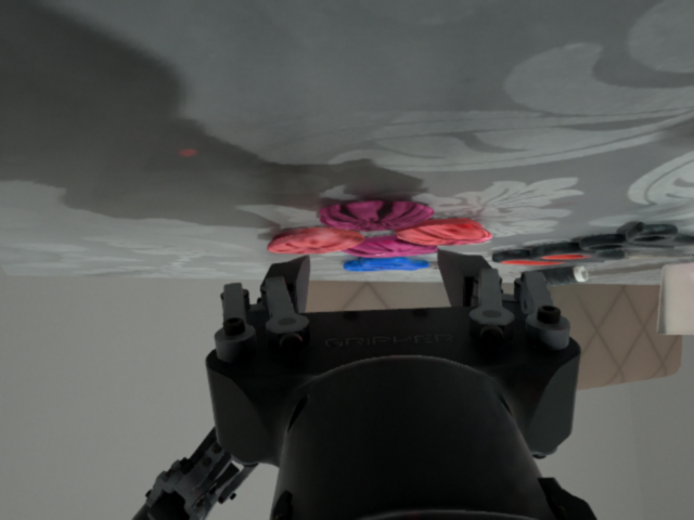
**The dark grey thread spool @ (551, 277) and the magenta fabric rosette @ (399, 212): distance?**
0.339 meters

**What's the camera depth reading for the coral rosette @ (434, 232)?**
0.245 meters

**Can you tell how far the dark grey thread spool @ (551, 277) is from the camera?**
0.490 meters

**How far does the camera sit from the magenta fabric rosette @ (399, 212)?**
0.205 meters

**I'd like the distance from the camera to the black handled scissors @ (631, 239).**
0.295 meters

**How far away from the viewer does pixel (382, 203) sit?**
0.200 meters

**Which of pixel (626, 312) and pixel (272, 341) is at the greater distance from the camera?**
Pixel (626, 312)

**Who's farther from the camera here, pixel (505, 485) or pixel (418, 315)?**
Pixel (418, 315)

